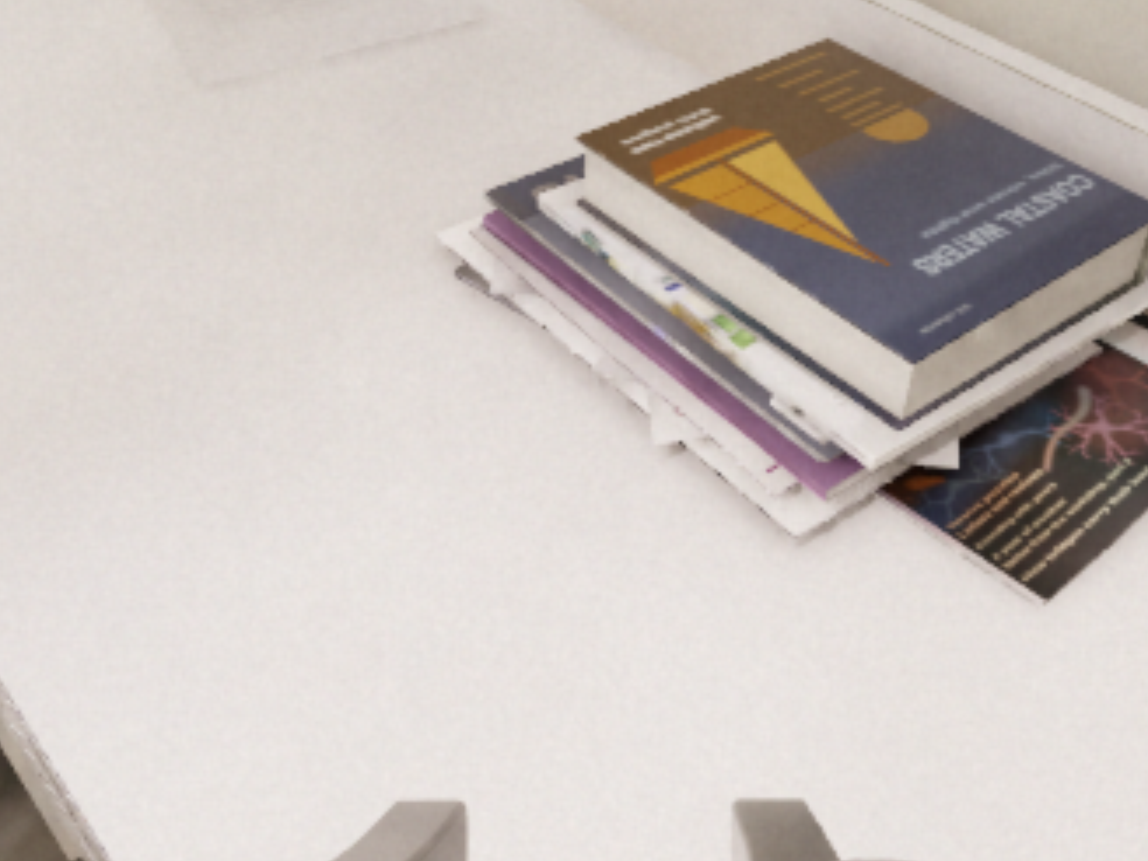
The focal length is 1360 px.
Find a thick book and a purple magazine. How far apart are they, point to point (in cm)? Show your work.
Thick book: at (824, 232), depth ≈ 66.0 cm
Purple magazine: at (743, 418), depth ≈ 64.8 cm
Difference across the image ≈ 9.9 cm
Depth difference = 66.0 − 64.8 = 1.2 cm
Straight-line distance = √(difference across the image² + depth difference²) = √(9.9² + 1.2²) = 10.0 cm
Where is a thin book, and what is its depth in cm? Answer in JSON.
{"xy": [733, 341], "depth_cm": 66.5}
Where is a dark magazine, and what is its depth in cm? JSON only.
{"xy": [1093, 418], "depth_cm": 68.0}
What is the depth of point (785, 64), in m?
0.779
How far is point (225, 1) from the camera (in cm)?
101.6
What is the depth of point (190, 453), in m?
0.672
